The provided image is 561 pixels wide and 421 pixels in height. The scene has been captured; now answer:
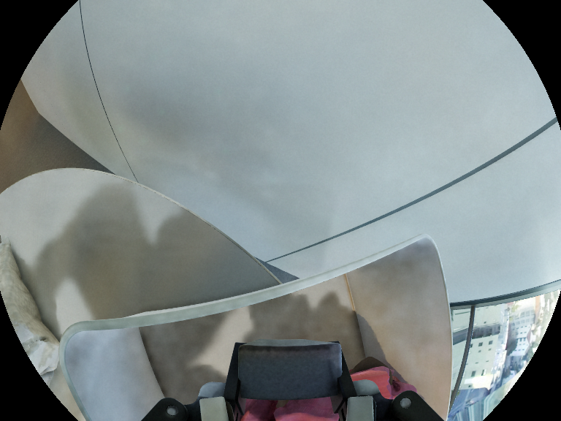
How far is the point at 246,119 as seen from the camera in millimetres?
369

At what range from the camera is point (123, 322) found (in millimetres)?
57

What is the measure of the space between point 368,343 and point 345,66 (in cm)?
40.6

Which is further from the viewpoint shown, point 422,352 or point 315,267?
point 315,267

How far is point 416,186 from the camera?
1.109ft

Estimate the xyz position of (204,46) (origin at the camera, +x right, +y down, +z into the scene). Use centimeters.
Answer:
(-12.8, -27.9, 24.4)

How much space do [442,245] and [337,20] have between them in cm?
59.6

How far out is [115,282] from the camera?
17.4cm

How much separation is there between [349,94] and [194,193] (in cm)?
72.3

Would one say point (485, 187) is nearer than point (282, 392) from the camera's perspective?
No

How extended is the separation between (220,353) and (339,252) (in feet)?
2.078

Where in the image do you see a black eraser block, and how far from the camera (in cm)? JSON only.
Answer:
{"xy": [299, 359], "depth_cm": 7.3}

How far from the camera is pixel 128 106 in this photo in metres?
0.437

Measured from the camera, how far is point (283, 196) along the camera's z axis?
22.07 inches

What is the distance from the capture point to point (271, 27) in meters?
0.197

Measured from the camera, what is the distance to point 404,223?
1.466 feet

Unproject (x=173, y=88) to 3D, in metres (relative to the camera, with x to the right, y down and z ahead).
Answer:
(-0.237, -0.271, 0.344)
